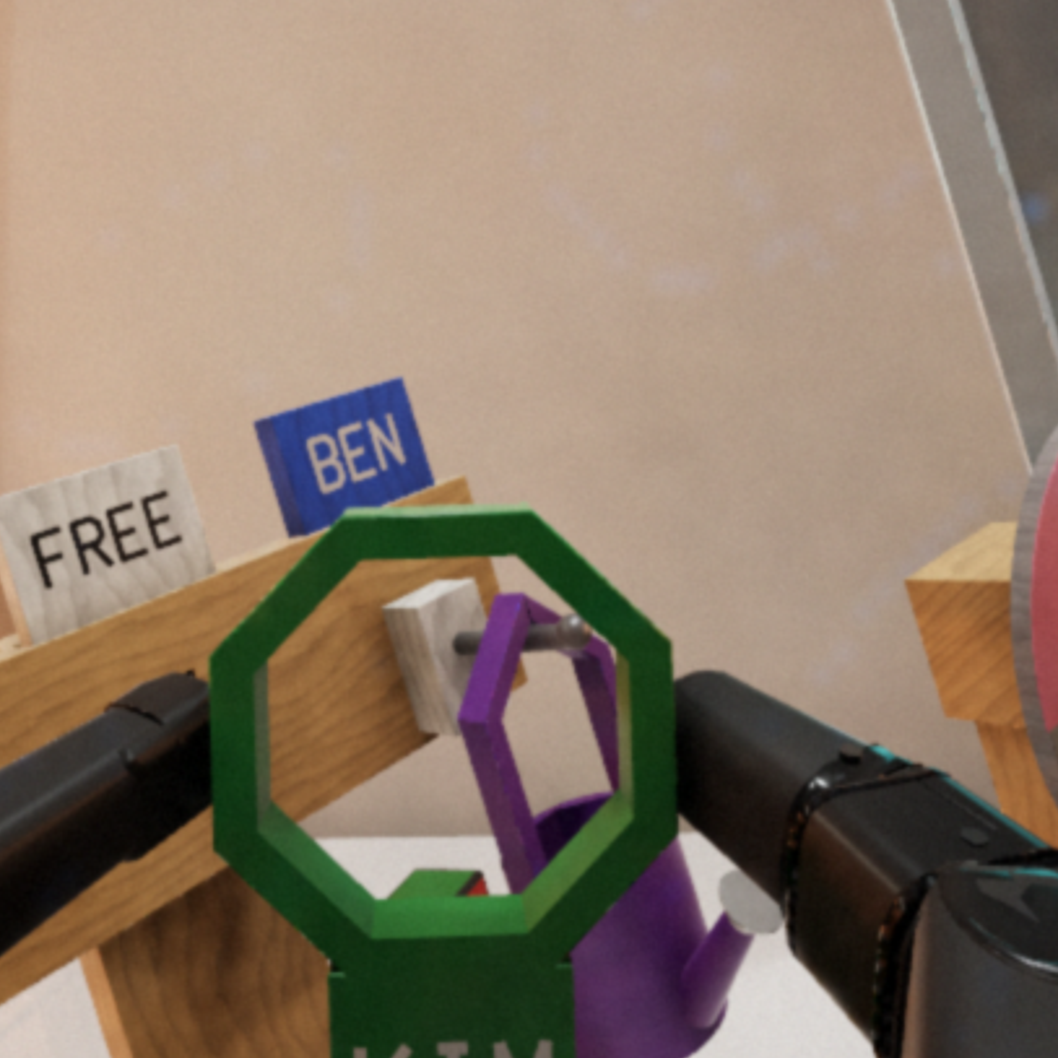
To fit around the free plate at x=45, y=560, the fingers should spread 4.4 cm.
